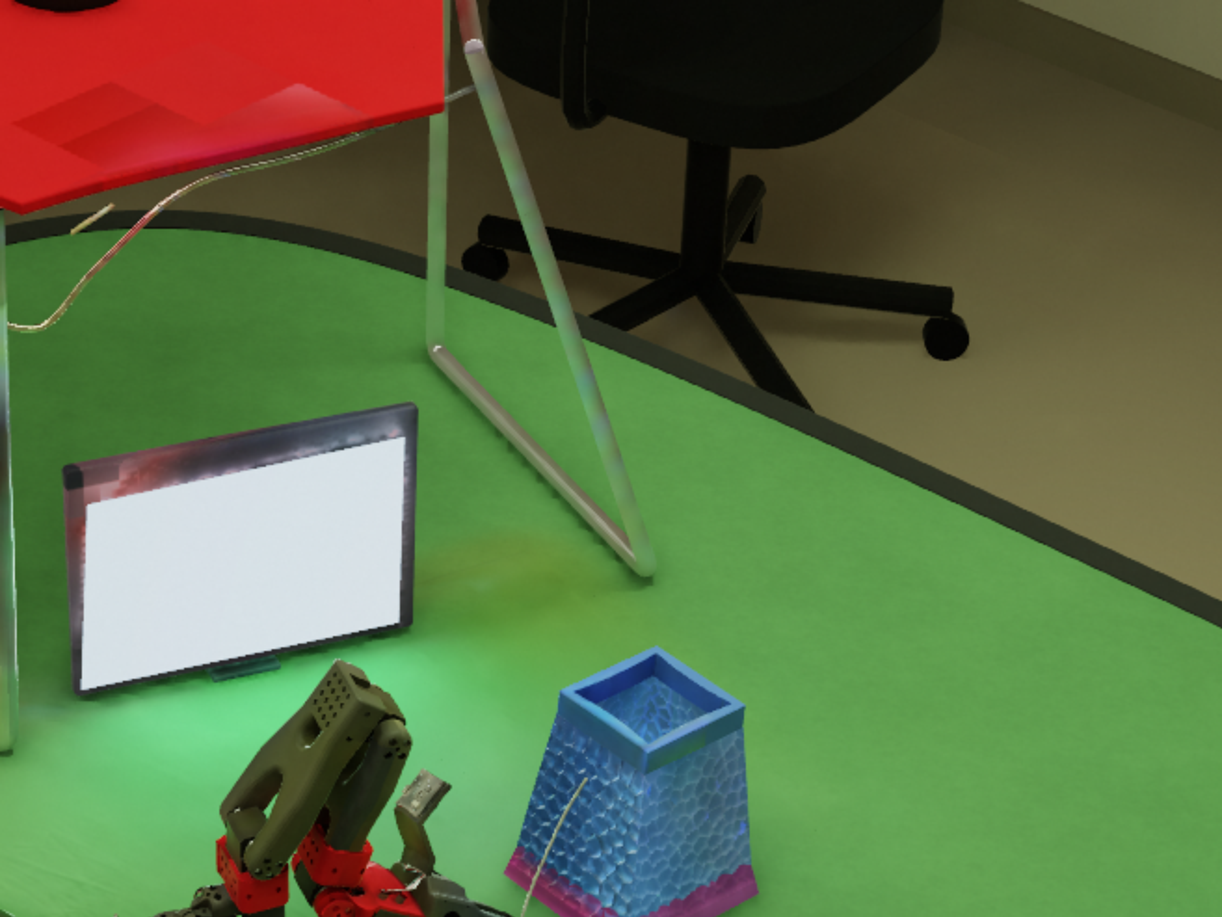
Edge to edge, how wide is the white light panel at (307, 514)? 0.27 meters
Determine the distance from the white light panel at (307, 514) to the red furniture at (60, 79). 0.37 meters
